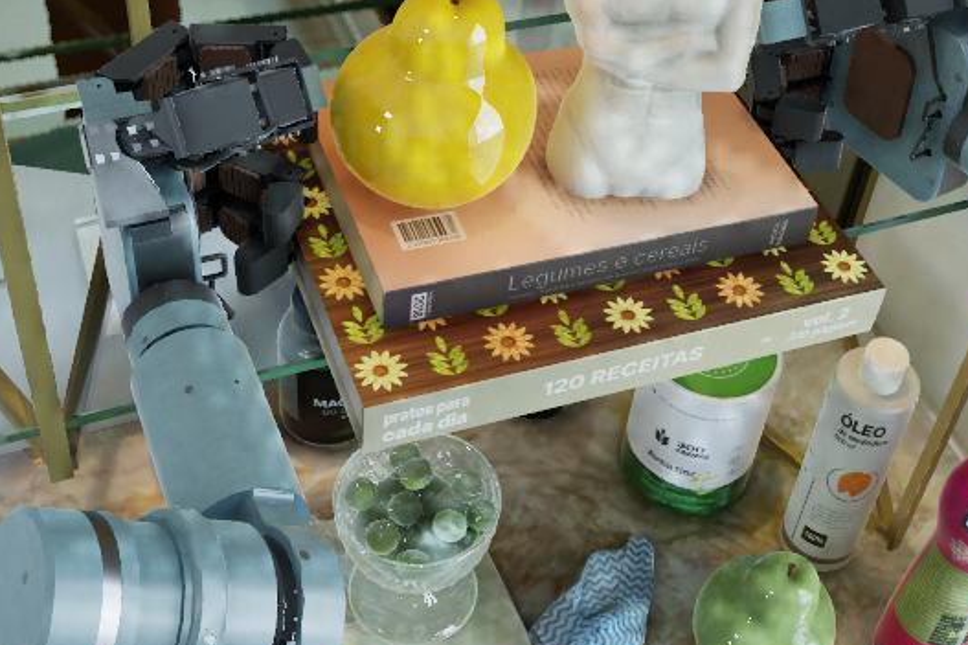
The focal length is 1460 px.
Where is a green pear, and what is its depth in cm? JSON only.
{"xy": [761, 625], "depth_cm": 99.4}
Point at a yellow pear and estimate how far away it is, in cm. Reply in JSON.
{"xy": [460, 96], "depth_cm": 65.4}
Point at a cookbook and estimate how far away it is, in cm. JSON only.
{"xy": [623, 326], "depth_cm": 69.4}
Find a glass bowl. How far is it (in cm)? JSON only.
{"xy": [414, 622], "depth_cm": 102.1}
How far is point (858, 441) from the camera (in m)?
1.001
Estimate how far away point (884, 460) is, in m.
1.019
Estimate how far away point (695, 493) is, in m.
1.115
